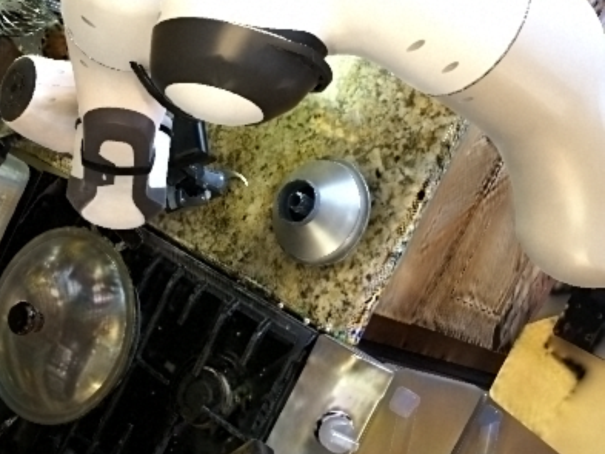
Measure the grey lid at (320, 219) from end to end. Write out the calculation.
True span ≈ 13.3 cm
Opposite edges: (320, 158), (320, 265)
Span in the image = 265 - 158 = 107 px
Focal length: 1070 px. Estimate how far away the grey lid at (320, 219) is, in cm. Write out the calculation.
Depth = focal length · true span / span in the image = 1070 · 13.3 / 107 = 133.0 cm
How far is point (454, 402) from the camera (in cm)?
149.4
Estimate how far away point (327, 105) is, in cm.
139.2
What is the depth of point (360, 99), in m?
1.364
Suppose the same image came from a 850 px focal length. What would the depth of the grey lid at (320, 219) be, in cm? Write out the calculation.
Depth = focal length · true span / span in the image = 850 · 13.3 / 107 = 105.7 cm
